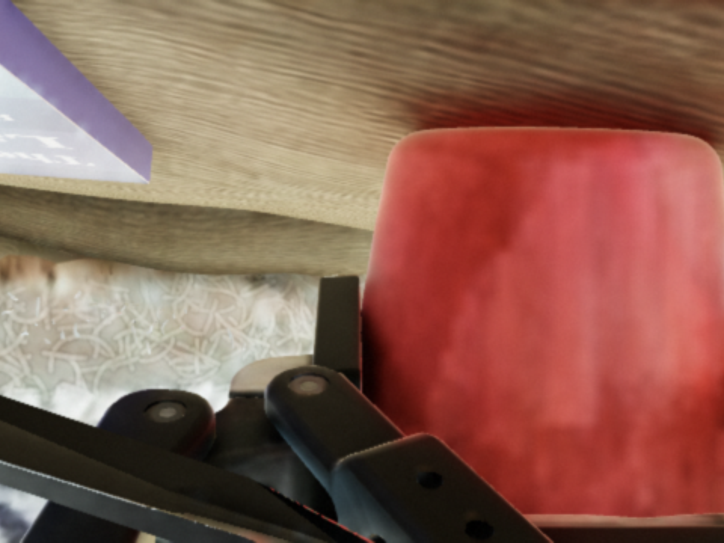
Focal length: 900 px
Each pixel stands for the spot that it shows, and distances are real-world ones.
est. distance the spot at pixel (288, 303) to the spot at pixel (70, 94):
29.4 cm
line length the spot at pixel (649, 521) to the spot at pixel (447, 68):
6.8 cm
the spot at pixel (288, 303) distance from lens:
44.4 cm
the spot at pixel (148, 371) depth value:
40.6 cm
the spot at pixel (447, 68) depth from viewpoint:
13.1 cm
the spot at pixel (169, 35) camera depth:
13.4 cm
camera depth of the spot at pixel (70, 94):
15.5 cm
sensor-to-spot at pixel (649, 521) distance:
10.0 cm
